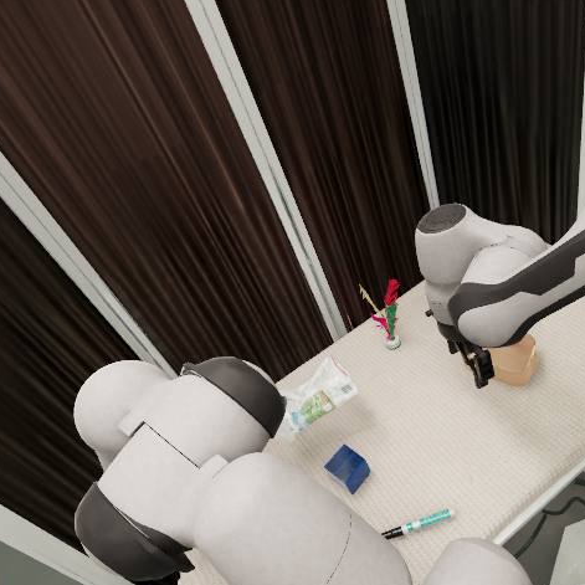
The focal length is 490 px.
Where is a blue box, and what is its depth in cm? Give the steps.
Position in the image: (350, 470)
Edges: (331, 457), (363, 481)
Size in the image = sqrt((363 - 331)^2 + (481 - 457)^2) = 40 px
Actual size ≈ 8.1 cm
Depth = focal length * actual size / size in the image = 490 * 8.1 / 40 = 99.2 cm
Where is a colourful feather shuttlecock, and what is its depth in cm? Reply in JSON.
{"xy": [390, 303], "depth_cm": 118.3}
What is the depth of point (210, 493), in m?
0.394
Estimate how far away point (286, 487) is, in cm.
39.5
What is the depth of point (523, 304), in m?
0.553
